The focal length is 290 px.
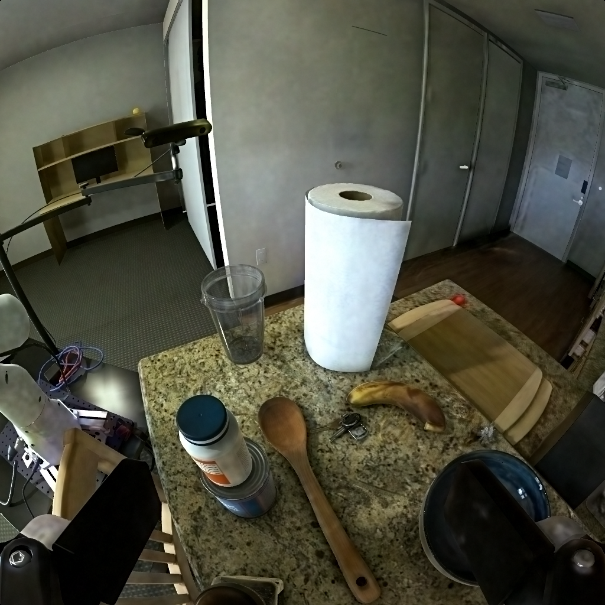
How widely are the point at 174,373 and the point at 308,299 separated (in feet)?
0.92

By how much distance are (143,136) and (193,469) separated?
2.124ft

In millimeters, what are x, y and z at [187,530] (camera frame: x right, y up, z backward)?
(-149, -296, -280)

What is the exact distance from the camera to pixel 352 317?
0.42 meters

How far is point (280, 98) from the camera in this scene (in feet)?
4.48

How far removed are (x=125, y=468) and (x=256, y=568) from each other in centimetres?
33.9

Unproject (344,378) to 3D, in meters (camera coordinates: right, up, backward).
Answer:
(0.073, -0.131, -0.491)

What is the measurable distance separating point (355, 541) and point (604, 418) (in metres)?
0.45

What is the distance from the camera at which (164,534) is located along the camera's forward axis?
16.14 inches

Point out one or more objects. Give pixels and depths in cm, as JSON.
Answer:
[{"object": "white paper towel roll", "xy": [339, 318], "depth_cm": 42.7}, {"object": "clear plastic cup", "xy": [234, 315], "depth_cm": 42.6}, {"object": "wooden spoon", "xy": [286, 429], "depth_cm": 40.4}, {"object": "keys", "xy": [361, 433], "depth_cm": 40.3}]

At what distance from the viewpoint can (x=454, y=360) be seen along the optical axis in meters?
0.62

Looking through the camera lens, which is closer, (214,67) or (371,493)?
(371,493)

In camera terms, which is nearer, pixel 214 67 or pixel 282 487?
pixel 282 487

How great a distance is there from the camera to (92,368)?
73.8cm

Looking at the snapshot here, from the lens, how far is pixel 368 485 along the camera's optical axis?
34.0cm

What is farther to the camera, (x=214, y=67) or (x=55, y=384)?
(x=214, y=67)

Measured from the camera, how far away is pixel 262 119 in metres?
1.40

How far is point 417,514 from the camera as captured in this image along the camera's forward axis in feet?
0.98
